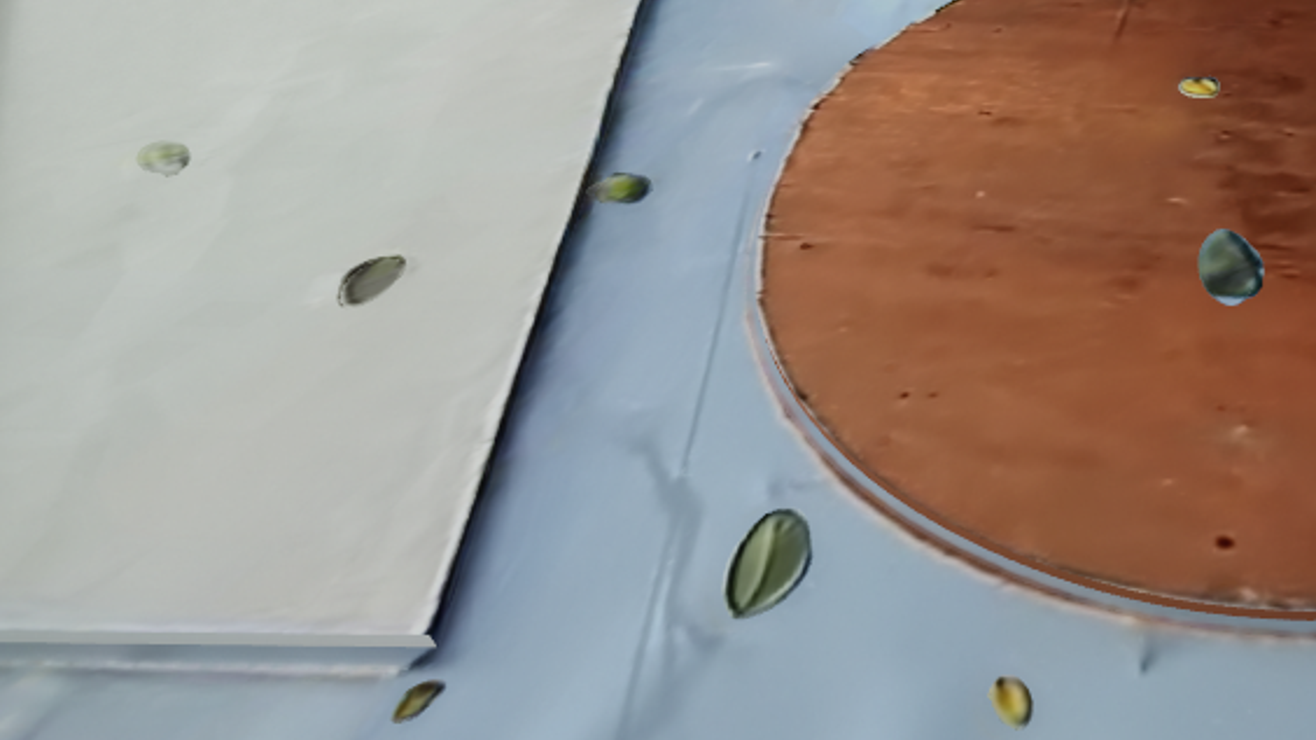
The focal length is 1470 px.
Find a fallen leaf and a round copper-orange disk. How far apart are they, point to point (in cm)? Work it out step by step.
Fallen leaf: at (773, 566), depth ≈ 66.2 cm
Round copper-orange disk: at (897, 311), depth ≈ 73.4 cm
Offset in the image plane ≈ 13.9 cm
Depth offset = 73.4 - 66.2 = 7.2 cm
Straight-line distance = sqrt(offset in the image plane^2 + depth offset^2) = sqrt(13.9^2 + 7.2^2) = 15.7 cm
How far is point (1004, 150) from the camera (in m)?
0.79
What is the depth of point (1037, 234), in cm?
74.5
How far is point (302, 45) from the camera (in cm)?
100.4
